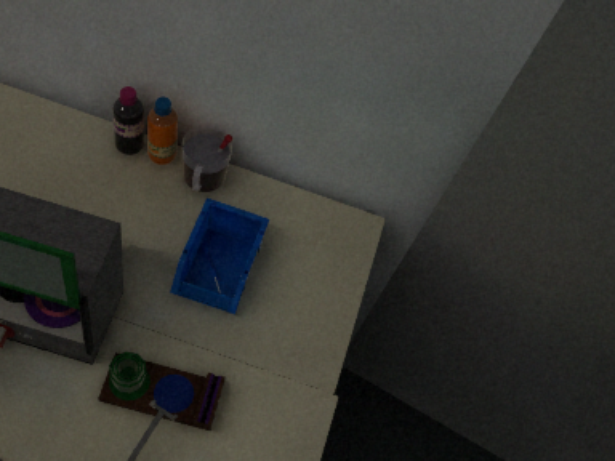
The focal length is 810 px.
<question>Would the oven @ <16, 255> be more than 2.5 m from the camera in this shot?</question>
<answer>Nope</answer>
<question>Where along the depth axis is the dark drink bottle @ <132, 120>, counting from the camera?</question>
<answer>About 1.50 m.</answer>
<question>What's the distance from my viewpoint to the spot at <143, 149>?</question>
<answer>It's about 1.61 m away.</answer>
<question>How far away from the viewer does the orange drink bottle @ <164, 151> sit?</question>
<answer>The orange drink bottle @ <164, 151> sits about 1.55 m away.</answer>
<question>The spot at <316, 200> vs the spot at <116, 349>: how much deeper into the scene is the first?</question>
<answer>That's about 0.23 m.</answer>
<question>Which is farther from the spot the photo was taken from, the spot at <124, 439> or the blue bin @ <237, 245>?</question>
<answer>That's the blue bin @ <237, 245>.</answer>
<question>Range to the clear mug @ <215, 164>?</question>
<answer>It's 1.53 m away.</answer>
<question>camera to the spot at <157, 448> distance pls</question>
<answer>1.31 m, roughly.</answer>
